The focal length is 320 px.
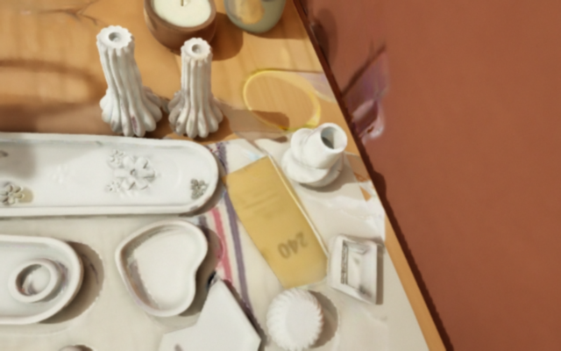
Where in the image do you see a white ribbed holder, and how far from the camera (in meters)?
[185,114], 0.292 meters

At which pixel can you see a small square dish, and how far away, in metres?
(358,276), 0.307 metres

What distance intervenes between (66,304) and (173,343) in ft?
0.270

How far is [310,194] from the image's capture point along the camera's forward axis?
332mm

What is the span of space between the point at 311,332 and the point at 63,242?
20.3cm

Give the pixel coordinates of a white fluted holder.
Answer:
(135,111)

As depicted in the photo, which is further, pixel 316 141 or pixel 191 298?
pixel 316 141

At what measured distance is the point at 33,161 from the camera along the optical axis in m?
0.265

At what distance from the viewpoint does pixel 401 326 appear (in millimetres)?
311

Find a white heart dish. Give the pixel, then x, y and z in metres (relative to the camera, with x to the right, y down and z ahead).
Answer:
(164,283), at (-0.095, 0.089, 0.261)

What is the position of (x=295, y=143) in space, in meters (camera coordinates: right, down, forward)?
(0.015, -0.031, 0.308)

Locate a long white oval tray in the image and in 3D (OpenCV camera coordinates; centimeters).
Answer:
[143,189], at (-12.1, 1.2, 28.0)

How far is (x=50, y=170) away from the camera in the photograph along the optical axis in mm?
266

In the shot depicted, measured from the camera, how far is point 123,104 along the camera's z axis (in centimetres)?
26.8

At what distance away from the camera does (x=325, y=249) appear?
31.6 centimetres

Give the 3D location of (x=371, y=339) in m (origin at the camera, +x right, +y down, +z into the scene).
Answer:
(0.085, 0.153, 0.299)

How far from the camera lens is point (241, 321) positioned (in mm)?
264

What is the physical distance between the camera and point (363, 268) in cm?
31.0

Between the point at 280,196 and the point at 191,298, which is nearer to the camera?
the point at 191,298

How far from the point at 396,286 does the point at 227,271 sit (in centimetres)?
17.2

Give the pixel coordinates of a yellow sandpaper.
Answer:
[291, 264]

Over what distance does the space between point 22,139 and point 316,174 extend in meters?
0.252
